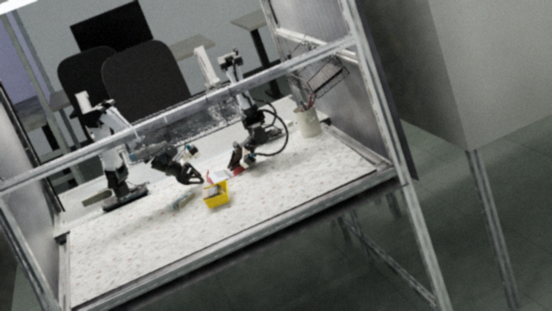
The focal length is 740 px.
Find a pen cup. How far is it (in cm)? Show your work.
Pixel: (308, 123)
Endpoints: (304, 111), (313, 137)
Span in the image = sqrt((313 - 304)^2 + (137 - 111)^2) = 28 px
Physical span ≈ 11.4 cm
Distance = focal length * physical span / span in the image = 740 * 11.4 / 28 = 301.3 cm
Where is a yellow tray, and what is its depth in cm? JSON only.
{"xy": [224, 183], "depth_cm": 278.9}
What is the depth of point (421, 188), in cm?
398.9
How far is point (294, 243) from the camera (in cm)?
391.8
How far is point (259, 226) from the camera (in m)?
2.427
